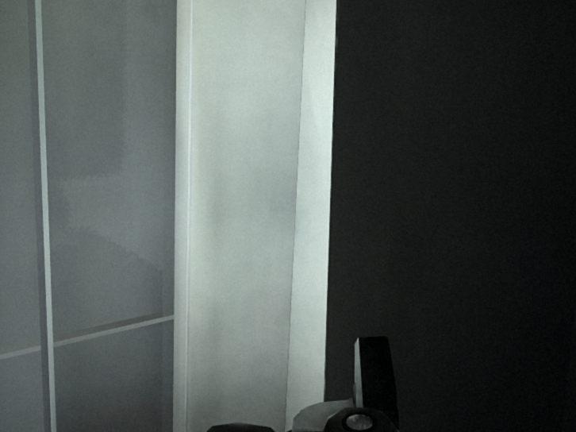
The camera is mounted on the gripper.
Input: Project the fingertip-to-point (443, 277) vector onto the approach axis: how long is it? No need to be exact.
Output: ~1 in
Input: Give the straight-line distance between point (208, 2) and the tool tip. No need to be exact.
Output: ~16 in
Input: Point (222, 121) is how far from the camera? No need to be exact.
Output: ~22 in
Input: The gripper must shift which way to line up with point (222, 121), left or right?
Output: left
